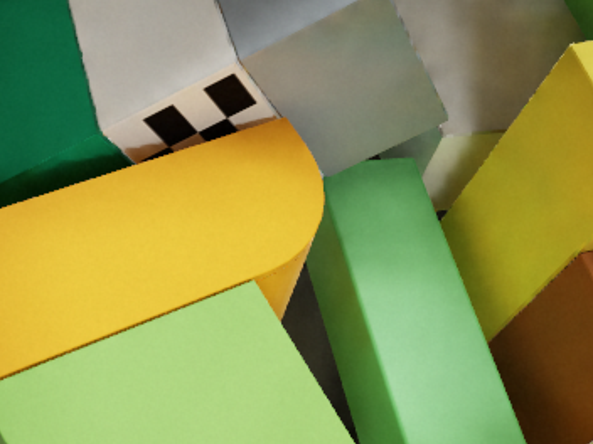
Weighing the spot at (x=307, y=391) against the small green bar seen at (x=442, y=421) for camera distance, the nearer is the spot at (x=307, y=391).
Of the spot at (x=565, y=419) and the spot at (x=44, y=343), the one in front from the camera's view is the spot at (x=44, y=343).
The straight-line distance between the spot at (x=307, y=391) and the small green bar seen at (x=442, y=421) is 2.8 centimetres.
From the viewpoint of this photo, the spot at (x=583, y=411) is 13.0 centimetres away.
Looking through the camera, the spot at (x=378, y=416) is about 13.3 centimetres away.
